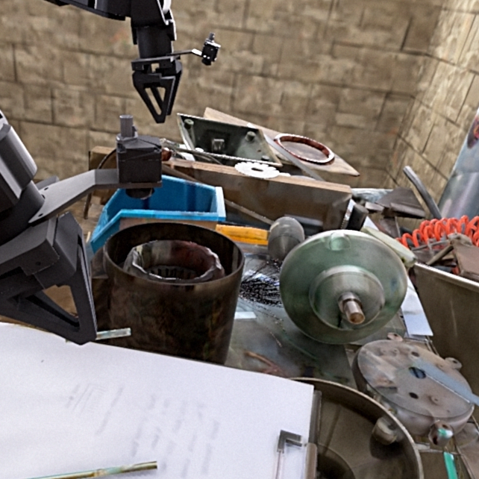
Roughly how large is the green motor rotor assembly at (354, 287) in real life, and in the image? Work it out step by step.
Physical span ≈ 15.4 cm
Opposite edges: (279, 287), (407, 287)
Span in the image = 407 − 279 = 128 px
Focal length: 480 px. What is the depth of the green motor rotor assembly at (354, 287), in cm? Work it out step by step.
Depth = focal length × physical span ÷ span in the image = 480 × 15.4 ÷ 128 = 57.8 cm
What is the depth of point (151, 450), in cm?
34.1
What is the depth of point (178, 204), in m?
0.800
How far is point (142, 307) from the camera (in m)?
0.478
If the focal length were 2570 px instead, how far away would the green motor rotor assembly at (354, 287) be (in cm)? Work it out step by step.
Depth = focal length × physical span ÷ span in the image = 2570 × 15.4 ÷ 128 = 309.2 cm
